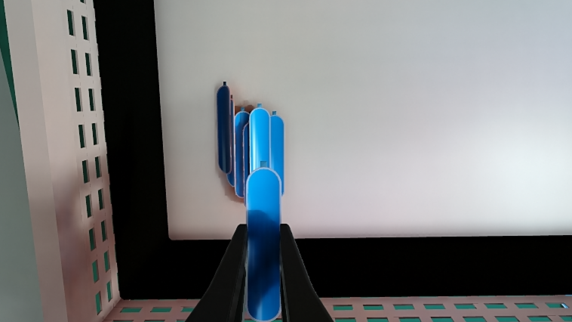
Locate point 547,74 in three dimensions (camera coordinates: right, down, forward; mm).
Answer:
(181, -60, 222)

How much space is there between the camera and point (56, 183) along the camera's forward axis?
0.131 metres

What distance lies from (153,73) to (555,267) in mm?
290

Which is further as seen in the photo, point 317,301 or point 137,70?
point 137,70

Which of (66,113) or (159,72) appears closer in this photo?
(66,113)

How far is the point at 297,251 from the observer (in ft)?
0.347

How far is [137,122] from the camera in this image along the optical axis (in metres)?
0.189

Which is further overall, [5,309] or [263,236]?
[5,309]

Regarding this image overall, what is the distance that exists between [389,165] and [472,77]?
0.083 meters

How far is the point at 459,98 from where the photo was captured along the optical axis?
222 millimetres

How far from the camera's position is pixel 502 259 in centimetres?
21.7

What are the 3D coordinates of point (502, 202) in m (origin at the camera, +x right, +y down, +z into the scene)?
(0.158, 0.030, 0.238)

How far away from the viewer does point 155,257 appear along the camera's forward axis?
0.213 m

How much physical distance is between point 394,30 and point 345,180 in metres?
0.109

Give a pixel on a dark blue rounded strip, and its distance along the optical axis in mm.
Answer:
(222, 101), 213 mm

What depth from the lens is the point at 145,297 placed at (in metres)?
0.181

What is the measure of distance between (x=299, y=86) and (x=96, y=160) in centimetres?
15.8

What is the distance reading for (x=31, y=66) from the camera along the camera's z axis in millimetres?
120
